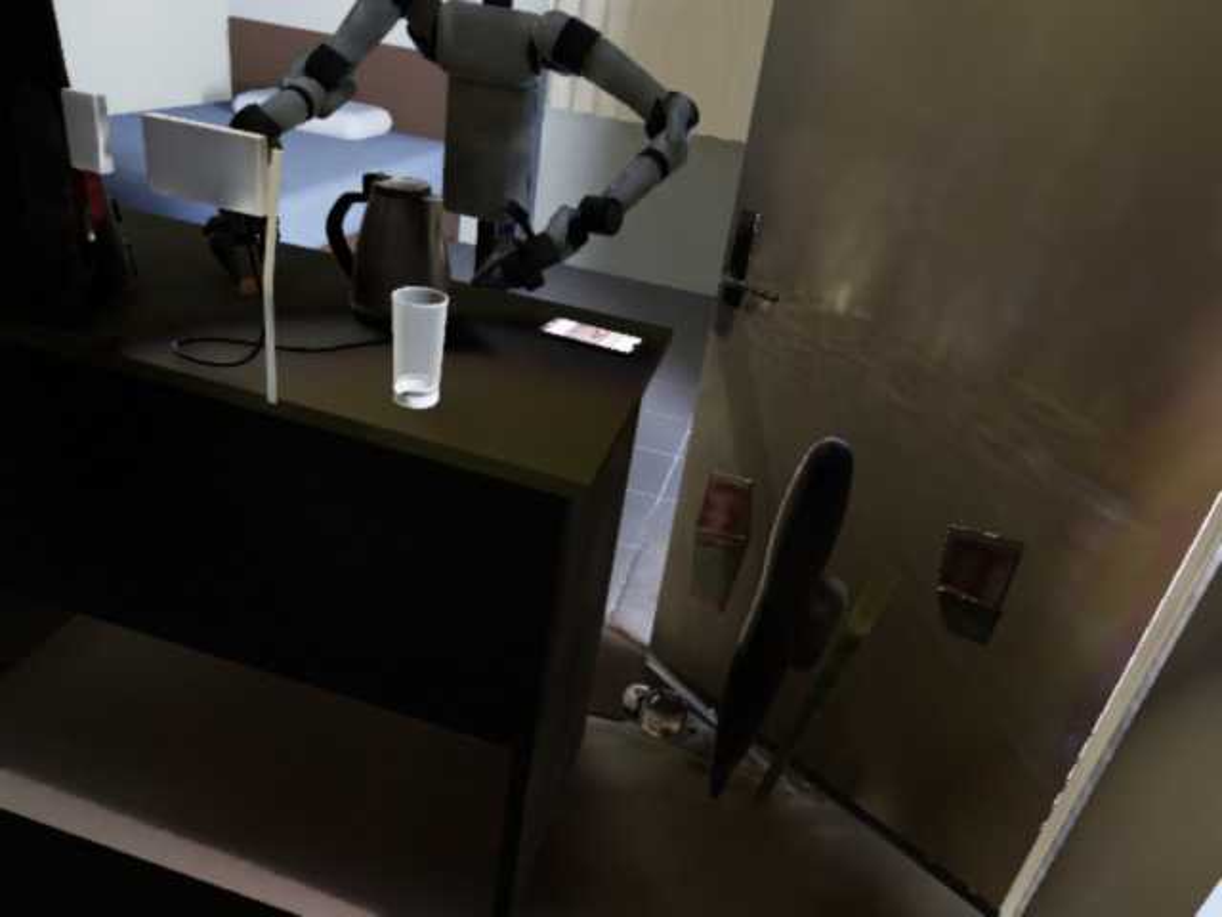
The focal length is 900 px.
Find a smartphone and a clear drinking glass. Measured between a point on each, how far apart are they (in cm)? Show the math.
Smartphone: at (579, 337), depth: about 141.6 cm
Clear drinking glass: at (417, 344), depth: about 109.3 cm
Difference in the image plane: about 19.4 cm
Depth difference = 141.6 - 109.3 = 32.3 cm
Distance = sqrt(difference in the image plane^2 + depth difference^2) = sqrt(19.4^2 + 32.3^2) = 37.7 cm
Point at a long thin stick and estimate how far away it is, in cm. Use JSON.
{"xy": [850, 644], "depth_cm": 111.2}
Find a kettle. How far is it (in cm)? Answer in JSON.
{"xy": [407, 211], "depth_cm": 127.7}
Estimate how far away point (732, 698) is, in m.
1.390
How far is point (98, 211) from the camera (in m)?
1.179
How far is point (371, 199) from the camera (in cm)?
129.0
